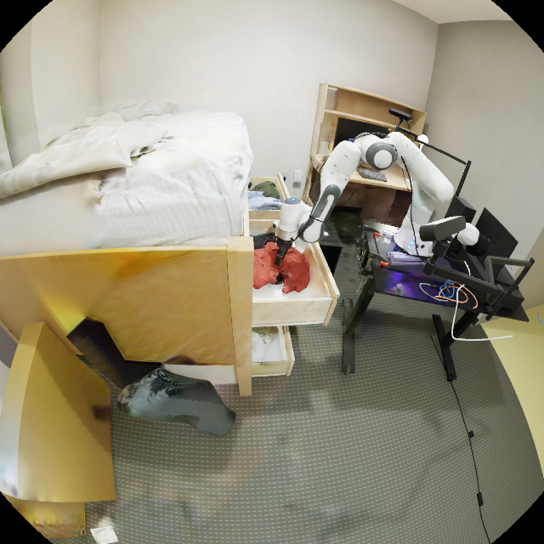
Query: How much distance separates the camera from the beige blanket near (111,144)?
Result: 497 millimetres.
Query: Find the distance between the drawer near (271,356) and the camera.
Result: 1380 millimetres.
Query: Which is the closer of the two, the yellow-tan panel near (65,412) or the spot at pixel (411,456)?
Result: The yellow-tan panel near (65,412).
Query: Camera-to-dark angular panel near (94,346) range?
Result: 776 millimetres.
